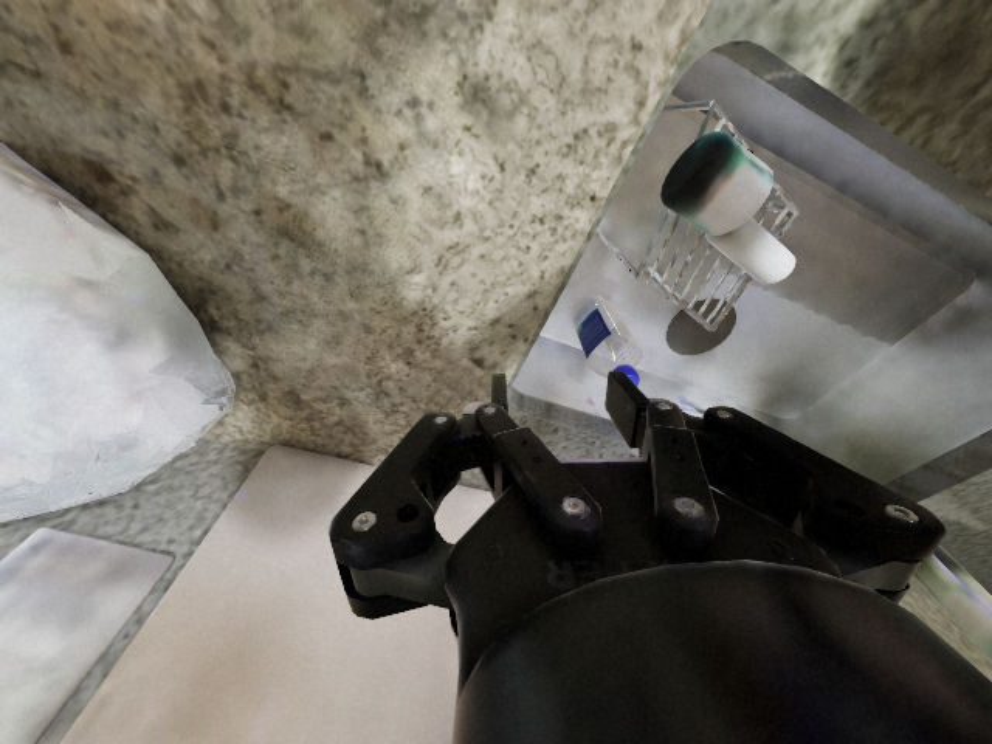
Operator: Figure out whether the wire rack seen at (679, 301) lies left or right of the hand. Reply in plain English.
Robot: For alignment with the wire rack seen at (679, 301), the direction of travel is right.
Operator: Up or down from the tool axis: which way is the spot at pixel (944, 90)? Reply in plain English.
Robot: In the end effector's frame, pointing straight at the spot at pixel (944, 90) requires the gripper to move up.
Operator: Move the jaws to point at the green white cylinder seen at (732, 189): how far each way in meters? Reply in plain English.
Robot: In the wrist camera view, aligning the jaws with the green white cylinder seen at (732, 189) takes a move of 0.126 m right and 0.104 m up.
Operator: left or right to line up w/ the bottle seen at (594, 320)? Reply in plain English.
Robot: In this image, the bottle seen at (594, 320) sits on the gripper's right.
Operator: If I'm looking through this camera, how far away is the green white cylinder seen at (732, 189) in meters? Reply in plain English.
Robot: Measured from the camera, the green white cylinder seen at (732, 189) is 0.217 m away.
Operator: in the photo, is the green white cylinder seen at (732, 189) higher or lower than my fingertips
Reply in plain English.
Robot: In the photo, the green white cylinder seen at (732, 189) appears higher than the fingertips.
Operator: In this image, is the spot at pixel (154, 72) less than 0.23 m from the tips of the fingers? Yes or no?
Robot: no
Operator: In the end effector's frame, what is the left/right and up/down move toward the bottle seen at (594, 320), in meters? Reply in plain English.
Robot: In the tool frame, pointing the fingers straight at the bottle seen at (594, 320) calls for a shift of 0.106 m right and 0.033 m down.
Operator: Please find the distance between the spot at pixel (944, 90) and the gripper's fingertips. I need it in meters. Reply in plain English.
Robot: The separation between the fingertips and the spot at pixel (944, 90) measures 0.305 m.
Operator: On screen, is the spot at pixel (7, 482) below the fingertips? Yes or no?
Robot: Yes.
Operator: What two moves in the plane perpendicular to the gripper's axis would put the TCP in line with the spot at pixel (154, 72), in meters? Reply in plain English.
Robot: The alignment correction needed for the spot at pixel (154, 72) in the gripper's frame is 0.238 m left and 0.166 m up.
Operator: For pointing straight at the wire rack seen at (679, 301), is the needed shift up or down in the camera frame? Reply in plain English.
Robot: In this camera frame, the fingers aim at the wire rack seen at (679, 301) once they move up.
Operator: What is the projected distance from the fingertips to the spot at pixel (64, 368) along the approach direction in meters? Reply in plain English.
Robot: In the gripper's forward direction, the gap from the tips to the spot at pixel (64, 368) measures 0.030 m.
